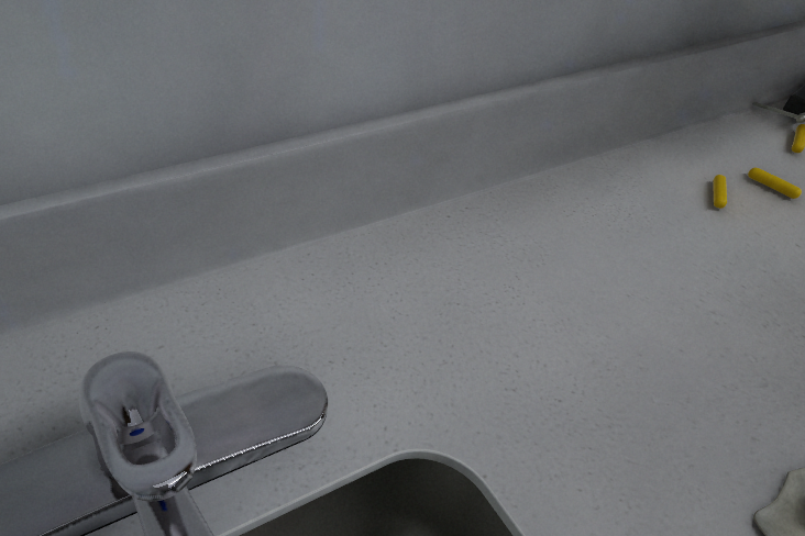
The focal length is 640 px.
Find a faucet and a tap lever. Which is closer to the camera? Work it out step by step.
Faucet: at (56, 492), depth ~ 36.4 cm
Tap lever: at (112, 399), depth ~ 31.1 cm
Compare the depths: 31.1 < 36.4
Closer to the camera: tap lever
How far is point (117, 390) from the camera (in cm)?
31.5
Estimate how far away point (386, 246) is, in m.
0.56
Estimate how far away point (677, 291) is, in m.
0.55
